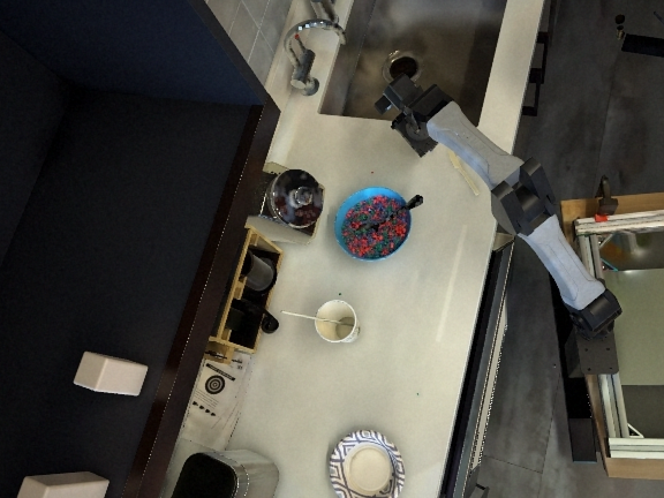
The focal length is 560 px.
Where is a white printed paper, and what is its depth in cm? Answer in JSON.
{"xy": [204, 434], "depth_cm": 129.5}
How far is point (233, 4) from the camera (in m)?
1.23
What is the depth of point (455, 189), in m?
1.29
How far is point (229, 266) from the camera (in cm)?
72.2
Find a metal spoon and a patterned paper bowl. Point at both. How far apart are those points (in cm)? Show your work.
Metal spoon: pixel (415, 203), depth ≈ 122.3 cm
Patterned paper bowl: pixel (375, 475), depth ≈ 115.1 cm
Difference in the image plane ≈ 56.9 cm
Depth difference = 122.3 - 115.1 = 7.2 cm
Straight-line distance = sqrt(difference in the image plane^2 + depth difference^2) = sqrt(56.9^2 + 7.2^2) = 57.4 cm
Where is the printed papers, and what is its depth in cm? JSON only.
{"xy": [218, 379], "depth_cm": 132.4}
